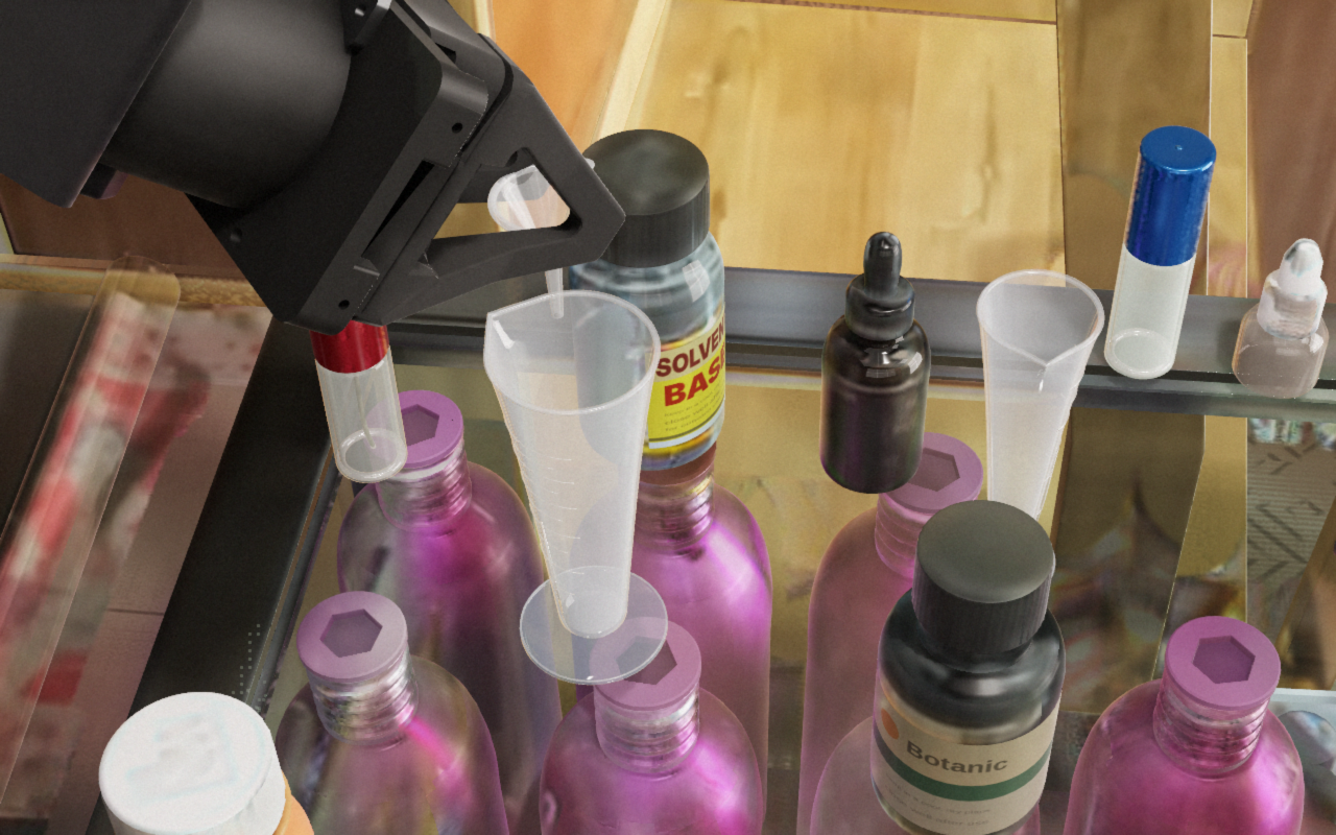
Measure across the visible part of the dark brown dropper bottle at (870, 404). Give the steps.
Real size: about 3.5 cm
Endpoints: (820, 401), (925, 408)
Size in pixels = sqrt((925 - 820)^2 + (408 - 401)^2) = 105 px
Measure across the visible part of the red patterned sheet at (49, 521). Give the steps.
Real size: about 7.5 cm
Endpoints: (11, 508), (94, 537)
Size in pixels = sqrt((94 - 11)^2 + (537 - 508)^2) = 88 px
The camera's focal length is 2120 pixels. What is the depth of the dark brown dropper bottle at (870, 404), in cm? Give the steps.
Depth = focal length * real size / size in pixels = 2120 * 3.5 / 105 = 70.7 cm
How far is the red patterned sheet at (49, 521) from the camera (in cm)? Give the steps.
Depth = focal length * real size / size in pixels = 2120 * 7.5 / 88 = 180.7 cm
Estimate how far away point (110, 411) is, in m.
1.92
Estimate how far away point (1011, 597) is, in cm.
54.8
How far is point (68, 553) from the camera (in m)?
1.81
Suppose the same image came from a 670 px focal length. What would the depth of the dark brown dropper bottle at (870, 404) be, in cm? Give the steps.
Depth = focal length * real size / size in pixels = 670 * 3.5 / 105 = 22.3 cm
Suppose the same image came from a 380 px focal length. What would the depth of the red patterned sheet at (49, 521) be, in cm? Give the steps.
Depth = focal length * real size / size in pixels = 380 * 7.5 / 88 = 32.4 cm
